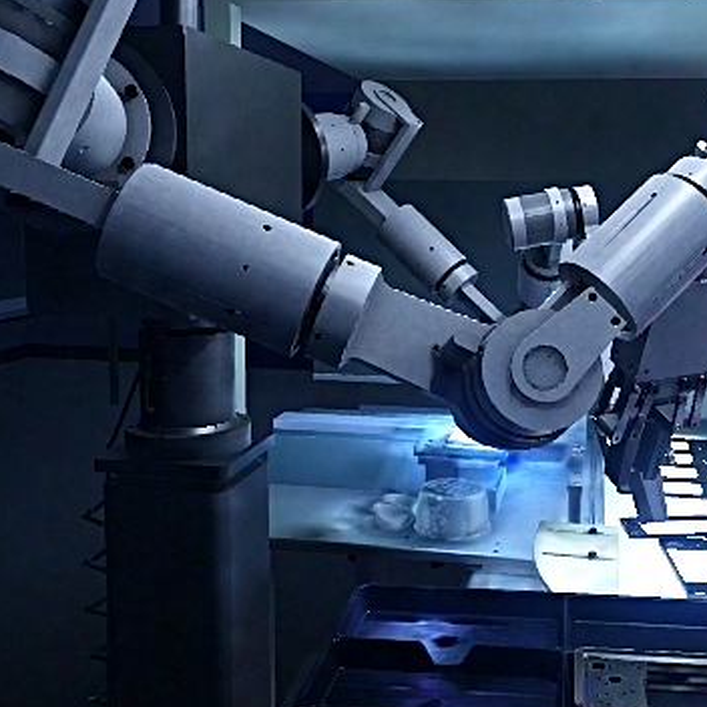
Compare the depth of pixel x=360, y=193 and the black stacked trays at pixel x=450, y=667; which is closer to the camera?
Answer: The black stacked trays at pixel x=450, y=667.
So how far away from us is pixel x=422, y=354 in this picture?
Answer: 54.7cm.
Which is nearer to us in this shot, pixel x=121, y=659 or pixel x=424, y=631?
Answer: Pixel x=424, y=631.
